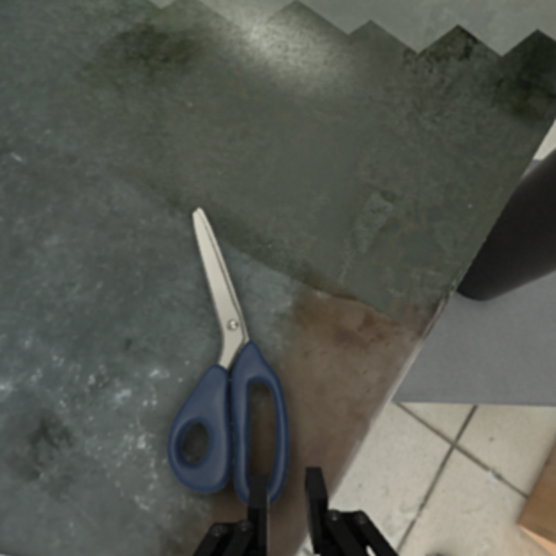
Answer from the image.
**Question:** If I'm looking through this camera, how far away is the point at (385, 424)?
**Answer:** 880 mm.

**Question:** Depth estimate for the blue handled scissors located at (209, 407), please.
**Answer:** 224 mm.

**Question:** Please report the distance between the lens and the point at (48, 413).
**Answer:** 235 mm.

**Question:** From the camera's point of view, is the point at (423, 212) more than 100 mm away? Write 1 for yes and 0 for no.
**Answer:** 1

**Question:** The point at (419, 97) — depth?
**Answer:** 300 mm.

